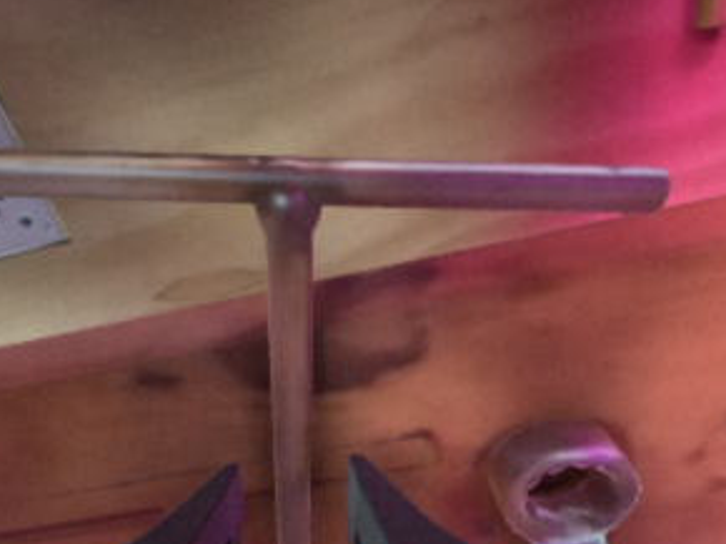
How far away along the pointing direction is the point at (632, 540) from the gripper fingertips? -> 1.6 cm
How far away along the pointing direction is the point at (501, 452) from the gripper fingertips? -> 0.7 cm
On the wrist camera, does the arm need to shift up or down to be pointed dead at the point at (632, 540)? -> down
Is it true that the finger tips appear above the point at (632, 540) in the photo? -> yes
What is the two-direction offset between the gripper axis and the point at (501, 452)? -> right by 4.6 cm, up by 0.3 cm
